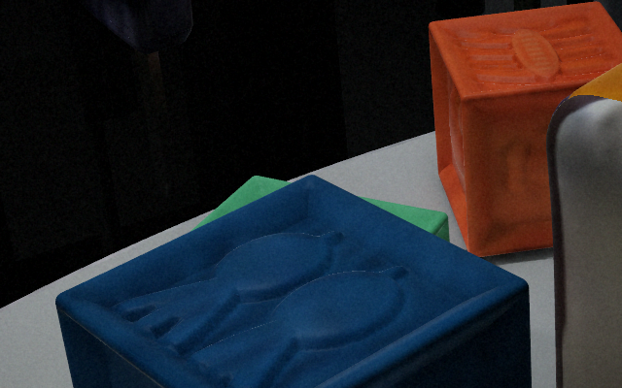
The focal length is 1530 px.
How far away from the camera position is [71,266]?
171.1 cm

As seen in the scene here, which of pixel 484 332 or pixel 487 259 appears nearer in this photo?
pixel 484 332

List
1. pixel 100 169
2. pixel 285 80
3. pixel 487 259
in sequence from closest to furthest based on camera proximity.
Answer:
pixel 487 259 < pixel 100 169 < pixel 285 80

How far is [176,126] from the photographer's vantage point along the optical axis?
2243 millimetres

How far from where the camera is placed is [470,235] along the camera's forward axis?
0.441m

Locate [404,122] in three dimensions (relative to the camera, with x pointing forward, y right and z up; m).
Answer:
(2.181, 0.133, 0.102)

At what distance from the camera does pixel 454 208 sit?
1.532 ft

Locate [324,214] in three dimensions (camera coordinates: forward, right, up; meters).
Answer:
(0.263, 0.002, -0.004)

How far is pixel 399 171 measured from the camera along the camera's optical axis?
498 mm

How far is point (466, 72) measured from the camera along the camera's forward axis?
43.7 centimetres

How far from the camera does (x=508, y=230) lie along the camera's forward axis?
445 mm

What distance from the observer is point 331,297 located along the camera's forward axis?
0.776 ft

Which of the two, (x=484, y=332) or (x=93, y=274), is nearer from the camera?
(x=484, y=332)

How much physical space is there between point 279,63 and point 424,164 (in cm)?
25.0

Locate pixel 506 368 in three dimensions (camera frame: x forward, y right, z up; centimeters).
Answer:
(23.9, 3.1, -2.7)

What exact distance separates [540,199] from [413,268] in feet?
0.665

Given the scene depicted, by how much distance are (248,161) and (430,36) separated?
296mm

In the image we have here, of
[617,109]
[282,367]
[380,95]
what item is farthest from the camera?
[380,95]

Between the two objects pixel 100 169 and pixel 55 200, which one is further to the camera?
pixel 55 200

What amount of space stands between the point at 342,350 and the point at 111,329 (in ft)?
0.116

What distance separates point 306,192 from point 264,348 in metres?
0.047

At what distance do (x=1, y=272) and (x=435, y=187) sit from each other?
4.049ft

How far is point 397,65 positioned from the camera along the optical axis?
2.355 meters
